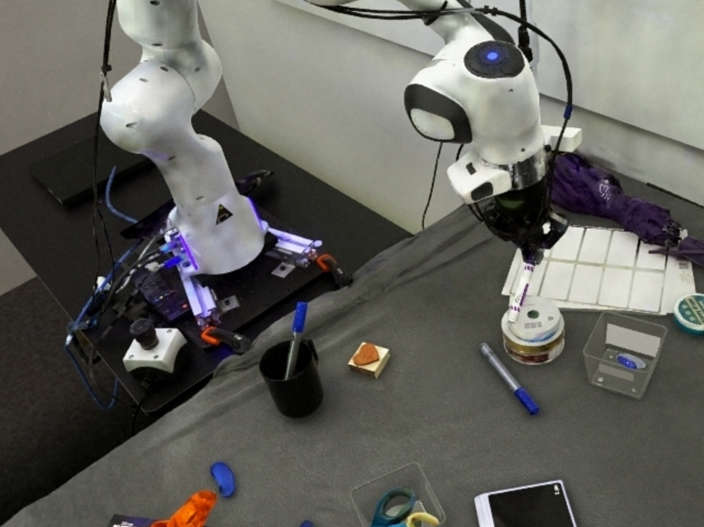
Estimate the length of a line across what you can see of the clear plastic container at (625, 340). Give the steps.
Actual size ≈ 11.8 cm
Edges: (608, 390), (633, 317)
Size in pixels = √((633 − 608)² + (390 − 317)²) = 77 px
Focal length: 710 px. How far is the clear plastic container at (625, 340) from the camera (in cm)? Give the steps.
Distance from the camera = focal length × actual size / size in pixels = 710 × 11.8 / 77 = 108.8 cm
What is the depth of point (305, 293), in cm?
135.3
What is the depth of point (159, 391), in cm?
121.9
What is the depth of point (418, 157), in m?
2.069
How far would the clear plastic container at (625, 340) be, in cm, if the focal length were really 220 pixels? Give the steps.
Distance from the camera = focal length × actual size / size in pixels = 220 × 11.8 / 77 = 33.7 cm
